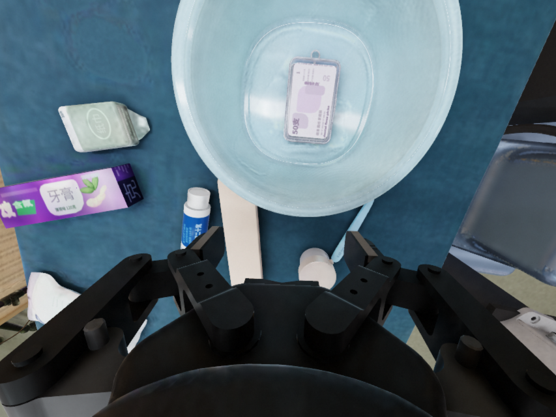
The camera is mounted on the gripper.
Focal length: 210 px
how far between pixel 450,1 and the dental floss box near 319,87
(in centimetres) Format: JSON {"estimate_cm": 12.2}
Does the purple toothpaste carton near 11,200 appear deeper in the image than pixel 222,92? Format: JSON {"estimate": true}
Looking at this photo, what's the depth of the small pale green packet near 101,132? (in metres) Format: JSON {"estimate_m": 0.274}
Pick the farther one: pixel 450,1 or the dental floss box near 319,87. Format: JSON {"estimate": "dental floss box near 319,87"}
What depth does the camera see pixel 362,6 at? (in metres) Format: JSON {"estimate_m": 0.220}
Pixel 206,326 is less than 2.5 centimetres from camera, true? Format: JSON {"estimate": false}
